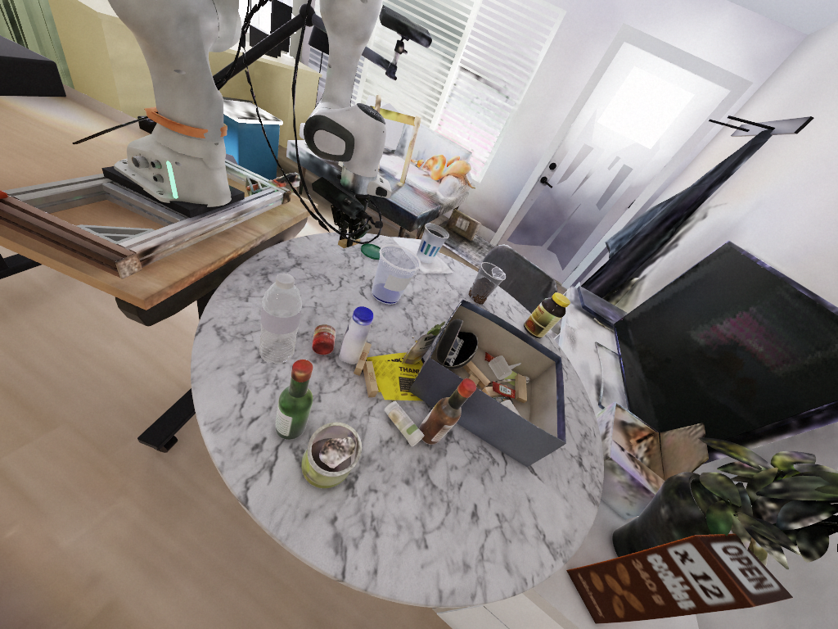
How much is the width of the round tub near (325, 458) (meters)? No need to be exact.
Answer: 0.08
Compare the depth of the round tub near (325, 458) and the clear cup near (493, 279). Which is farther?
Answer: clear cup
